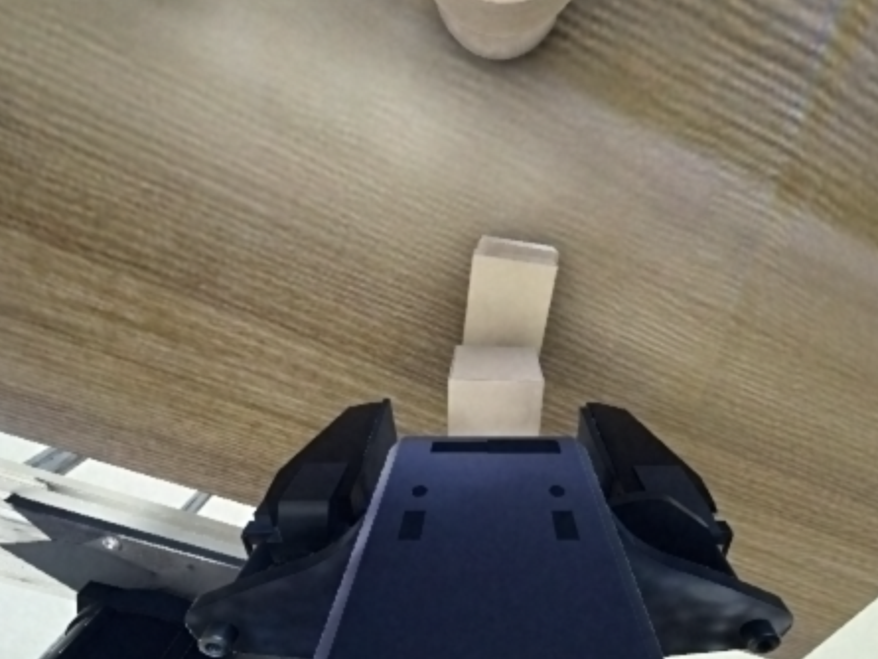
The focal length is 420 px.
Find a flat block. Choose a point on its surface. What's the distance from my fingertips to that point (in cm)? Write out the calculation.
Where the fingertips would meet: pixel (488, 433), depth ≈ 13.1 cm
Flat block: pixel (494, 302), depth ≈ 14.9 cm
Forward = object depth - fingertip depth = 14.9 - 13.1 = 1.8 cm
Right of the fingertips ≈ 0.2 cm
Down from the fingertips ≈ -4.4 cm
Total distance = √(forward² + right² + down²) = √(1.8² + 0.2² + (-4.4)²) = 4.8 cm
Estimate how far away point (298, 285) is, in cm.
17.6
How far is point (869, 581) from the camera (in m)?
0.254
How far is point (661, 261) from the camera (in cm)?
17.2
